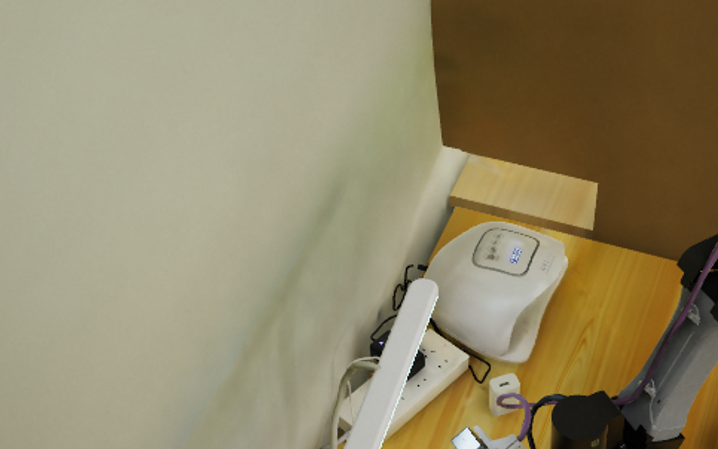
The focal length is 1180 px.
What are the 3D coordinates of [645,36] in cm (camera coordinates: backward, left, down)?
(-149.3, -36.0, -23.6)

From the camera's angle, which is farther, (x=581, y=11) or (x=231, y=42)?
(x=581, y=11)

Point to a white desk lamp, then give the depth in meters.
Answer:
[390, 366], 1.186 meters

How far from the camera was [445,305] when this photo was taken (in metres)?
1.623

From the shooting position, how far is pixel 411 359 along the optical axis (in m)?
1.194

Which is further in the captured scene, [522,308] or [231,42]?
[522,308]

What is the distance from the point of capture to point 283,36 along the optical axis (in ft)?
3.740

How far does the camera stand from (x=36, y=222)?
2.691 ft

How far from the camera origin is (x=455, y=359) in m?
1.582

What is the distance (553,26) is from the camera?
153.4 cm

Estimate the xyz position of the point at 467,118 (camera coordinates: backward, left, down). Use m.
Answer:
(-1.697, -0.155, -0.152)

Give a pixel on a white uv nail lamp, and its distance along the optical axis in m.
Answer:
(495, 321), 1.591 m

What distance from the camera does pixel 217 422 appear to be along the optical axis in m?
1.206

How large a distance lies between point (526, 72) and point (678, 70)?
0.201 metres

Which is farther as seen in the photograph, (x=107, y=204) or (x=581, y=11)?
(x=581, y=11)

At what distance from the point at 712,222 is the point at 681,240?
61 mm

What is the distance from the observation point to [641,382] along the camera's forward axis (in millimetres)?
1226

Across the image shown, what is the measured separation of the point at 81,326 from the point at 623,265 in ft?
3.316

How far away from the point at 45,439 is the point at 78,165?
21.5 cm
